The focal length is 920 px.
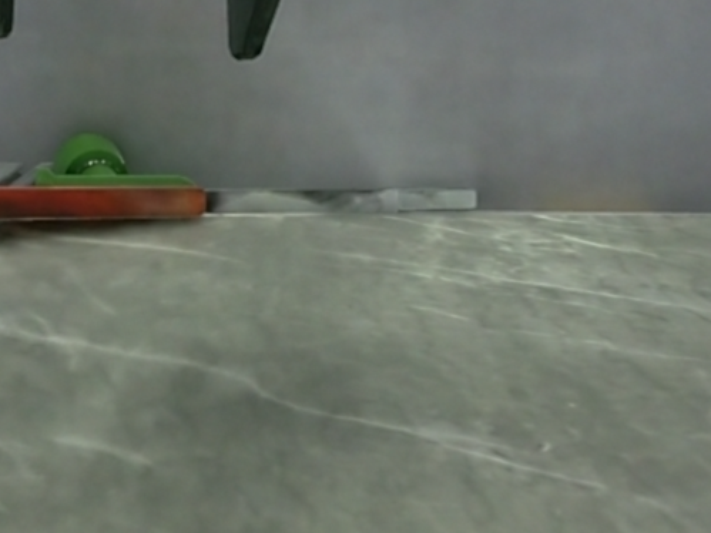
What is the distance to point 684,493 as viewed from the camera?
202mm

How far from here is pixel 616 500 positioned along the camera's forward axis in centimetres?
19.9

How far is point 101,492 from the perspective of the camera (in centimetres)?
19.9

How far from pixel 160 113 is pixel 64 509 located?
0.29 metres

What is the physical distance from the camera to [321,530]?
0.19 m

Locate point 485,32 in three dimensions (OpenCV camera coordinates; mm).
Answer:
(61, -111, 432)

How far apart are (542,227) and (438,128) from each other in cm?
10.6

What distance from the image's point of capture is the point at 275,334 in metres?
0.27

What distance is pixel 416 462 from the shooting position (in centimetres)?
21.1

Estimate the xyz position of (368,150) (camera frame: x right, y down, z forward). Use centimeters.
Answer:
(0.6, -5.8, 45.4)

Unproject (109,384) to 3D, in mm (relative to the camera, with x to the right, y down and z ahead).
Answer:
(-66, 31, 244)

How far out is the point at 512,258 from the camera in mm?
331

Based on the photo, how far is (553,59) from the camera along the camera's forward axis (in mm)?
436

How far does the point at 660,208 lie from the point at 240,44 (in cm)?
29.1

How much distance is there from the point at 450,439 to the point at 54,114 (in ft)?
1.02

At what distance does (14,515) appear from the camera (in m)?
0.19

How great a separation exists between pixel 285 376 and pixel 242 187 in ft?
0.75
